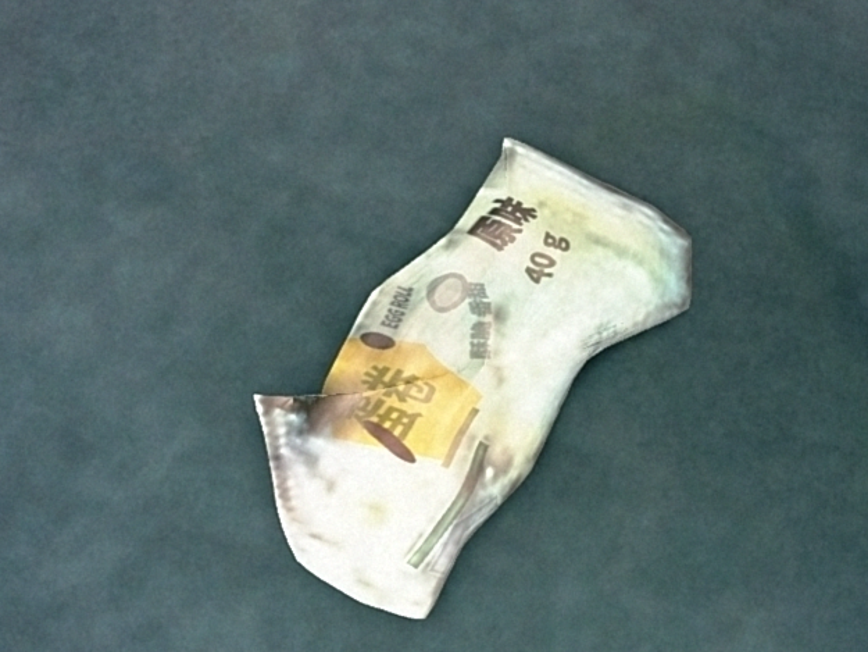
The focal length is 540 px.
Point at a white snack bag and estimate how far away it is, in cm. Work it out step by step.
Location: (463, 364)
Edge pixels: (295, 558), (612, 186)
Span in the image = √((612 - 295)² + (558 - 186)²) = 489 px
True span ≈ 20.1 cm
Depth = focal length × true span / span in the image = 540 × 20.1 / 489 = 22.2 cm
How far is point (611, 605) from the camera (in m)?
0.21
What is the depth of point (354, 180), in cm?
25.2
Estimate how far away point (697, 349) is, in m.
0.24
